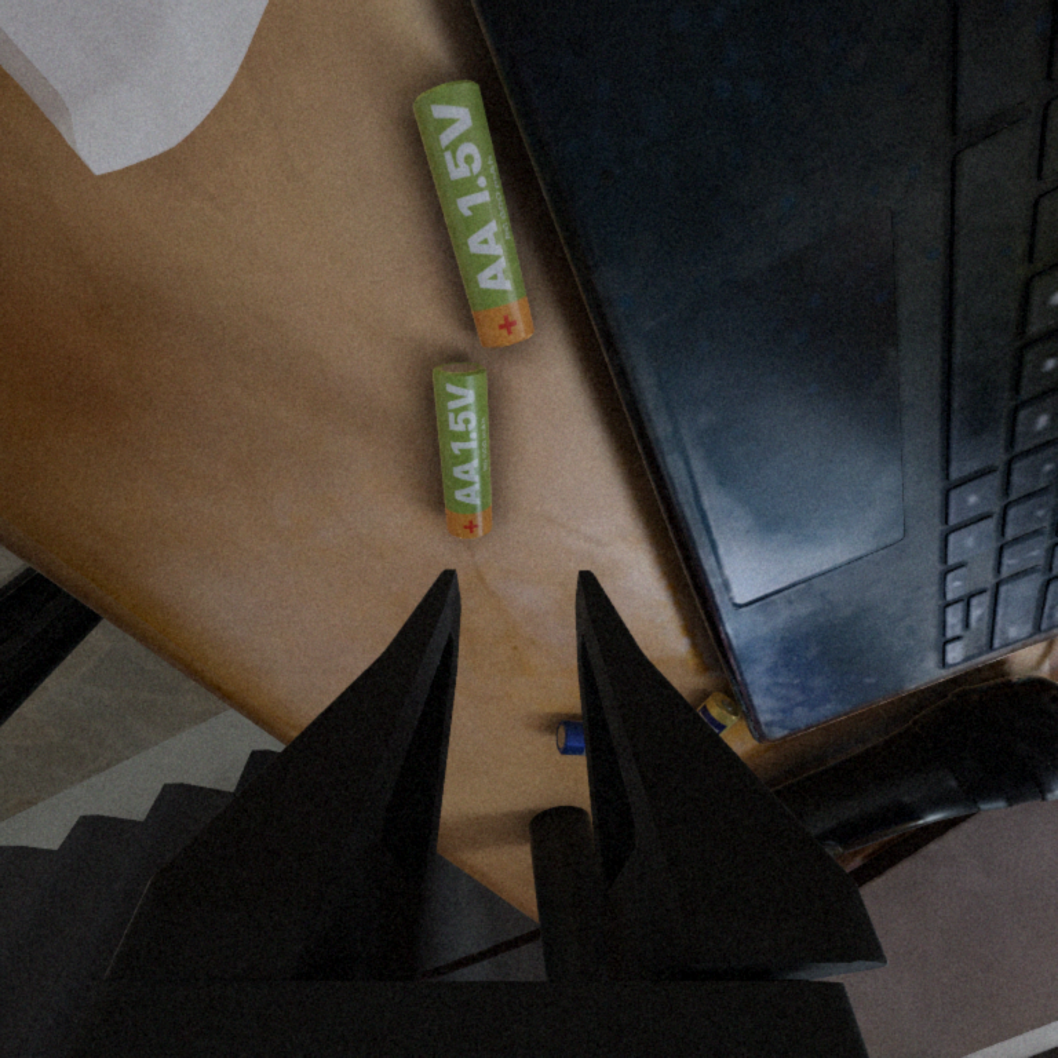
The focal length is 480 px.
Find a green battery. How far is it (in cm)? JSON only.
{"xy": [458, 380], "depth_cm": 12.1}
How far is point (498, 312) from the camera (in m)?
0.114
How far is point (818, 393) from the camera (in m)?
0.135
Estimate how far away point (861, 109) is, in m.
0.102
